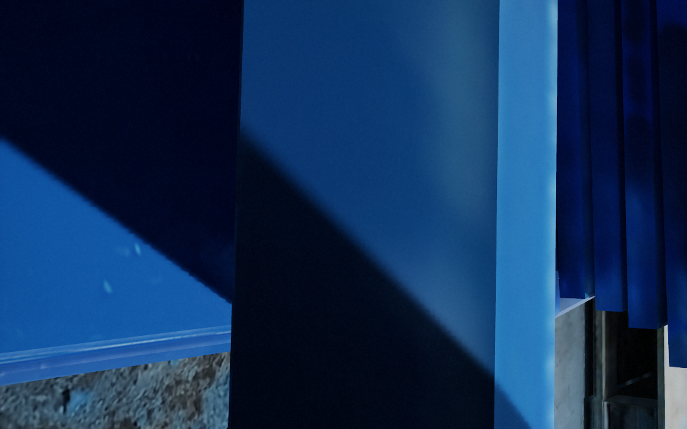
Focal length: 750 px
I want to know how far the spot at pixel (140,371) is from the camera. Use cm. A rough figure will do.

Roughly 69 centimetres.

I want to know how far the spot at pixel (132,415) is from the camera. Use cm. A rough figure will do.

Roughly 68 centimetres.

I want to know how far the spot at pixel (329,1) is from the camera. Use cm. A rough figure will do.

Roughly 6 centimetres.

